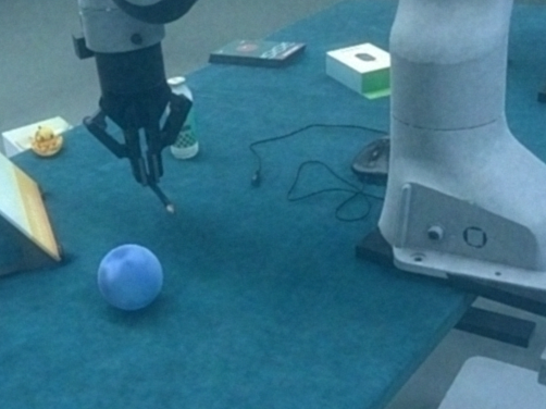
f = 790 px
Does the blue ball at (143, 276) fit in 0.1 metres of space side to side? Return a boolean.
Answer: true
